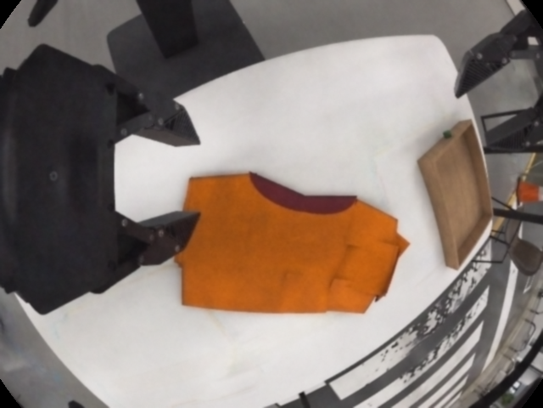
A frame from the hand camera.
How far forward until the jaws are level with the shirt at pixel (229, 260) (centimetres)? No need to be exact.
~8 cm
Give the horizontal offset in the image from the fingertips to the shirt. Use centimetres. No need to be exact.
right: 1 cm
how far is the spot at pixel (285, 132) off the gripper centerline, left or right (centimetres)? No need to be exact.
right: 8 cm
